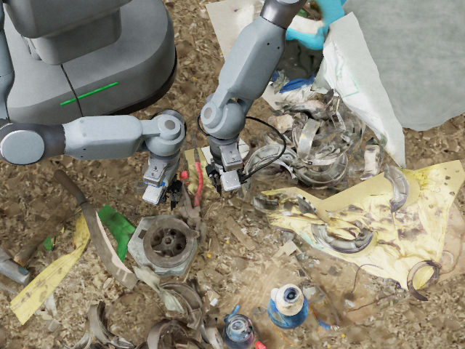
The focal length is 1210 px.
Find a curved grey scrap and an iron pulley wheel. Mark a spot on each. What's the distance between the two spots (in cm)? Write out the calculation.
Curved grey scrap: at (333, 175), depth ~ 317.1 cm
Iron pulley wheel: at (172, 235), depth ~ 309.8 cm
Gap in the image plane ~ 44.5 cm
Depth gap = 317.1 - 309.8 = 7.3 cm
Straight-line distance = sqrt(gap in the image plane**2 + depth gap**2) = sqrt(44.5**2 + 7.3**2) = 45.1 cm
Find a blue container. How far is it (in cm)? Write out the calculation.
Position in the image: (286, 305)
Opposite edges: (267, 306), (308, 306)
Size in pixels = 308 - 267 = 41 px
Actual size ~ 10.3 cm
Distance = focal length * actual size / size in pixels = 1210 * 10.3 / 41 = 304.0 cm
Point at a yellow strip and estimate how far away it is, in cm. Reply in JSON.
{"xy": [46, 286], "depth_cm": 307.4}
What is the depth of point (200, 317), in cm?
302.8
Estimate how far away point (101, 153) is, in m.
2.786
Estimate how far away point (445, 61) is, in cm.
323.1
